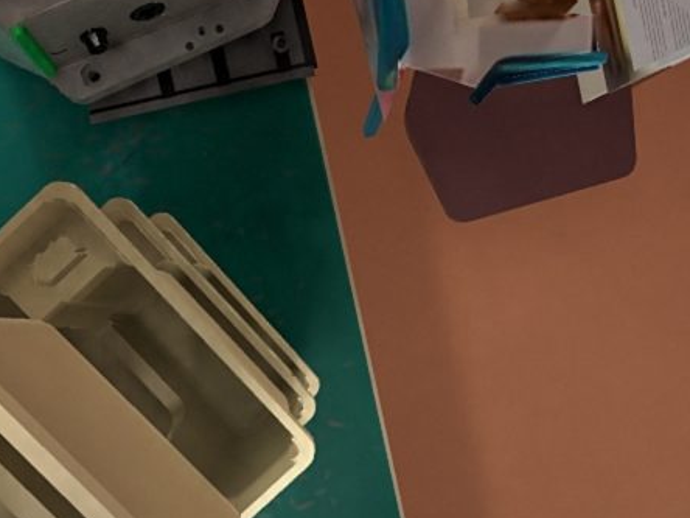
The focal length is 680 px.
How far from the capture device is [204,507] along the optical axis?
17.8cm

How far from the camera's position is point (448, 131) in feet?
3.64

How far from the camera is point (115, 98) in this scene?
1.593 ft

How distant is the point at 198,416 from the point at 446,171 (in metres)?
0.85

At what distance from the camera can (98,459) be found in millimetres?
145

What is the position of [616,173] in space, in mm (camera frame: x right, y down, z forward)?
(432, -135, 1122)

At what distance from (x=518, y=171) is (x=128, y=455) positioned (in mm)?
1024

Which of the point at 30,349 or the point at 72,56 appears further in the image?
the point at 72,56

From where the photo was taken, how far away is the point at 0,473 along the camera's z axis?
192 millimetres

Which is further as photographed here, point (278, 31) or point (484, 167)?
point (484, 167)

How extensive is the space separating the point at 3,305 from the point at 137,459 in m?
0.17

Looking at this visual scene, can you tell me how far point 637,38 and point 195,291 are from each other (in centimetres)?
78.6

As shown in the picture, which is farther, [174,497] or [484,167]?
[484,167]

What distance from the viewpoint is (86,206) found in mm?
247

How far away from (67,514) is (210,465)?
98 mm

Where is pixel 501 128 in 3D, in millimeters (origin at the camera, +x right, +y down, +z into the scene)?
(247, -206, 1114)

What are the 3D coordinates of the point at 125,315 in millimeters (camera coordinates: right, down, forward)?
(-109, 28, 333)

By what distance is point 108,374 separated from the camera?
13.75 inches

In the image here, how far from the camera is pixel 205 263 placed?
0.39 metres

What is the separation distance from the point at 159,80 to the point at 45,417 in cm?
38.8

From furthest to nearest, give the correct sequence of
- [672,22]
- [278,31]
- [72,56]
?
[672,22] → [278,31] → [72,56]

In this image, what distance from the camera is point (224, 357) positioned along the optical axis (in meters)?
0.25

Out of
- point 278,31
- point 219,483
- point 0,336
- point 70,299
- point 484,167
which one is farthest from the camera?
point 484,167
